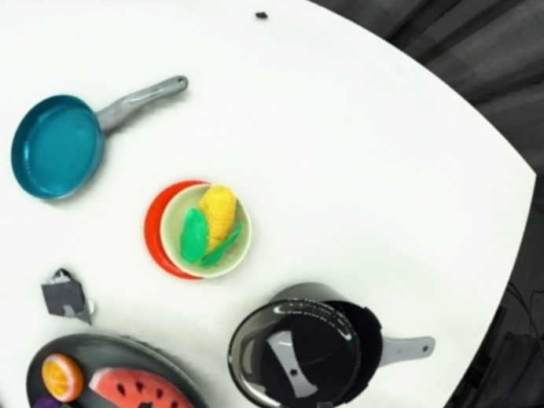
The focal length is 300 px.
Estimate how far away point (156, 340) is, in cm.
31.2
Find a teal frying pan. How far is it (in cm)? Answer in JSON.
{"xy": [42, 157], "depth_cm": 27.5}
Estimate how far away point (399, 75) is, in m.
0.280
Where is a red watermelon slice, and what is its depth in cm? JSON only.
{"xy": [174, 404], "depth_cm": 27.9}
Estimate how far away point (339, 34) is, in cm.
27.1
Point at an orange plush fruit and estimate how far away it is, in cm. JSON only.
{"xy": [68, 383], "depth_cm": 26.9}
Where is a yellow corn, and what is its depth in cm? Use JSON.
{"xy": [208, 215], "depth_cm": 23.9}
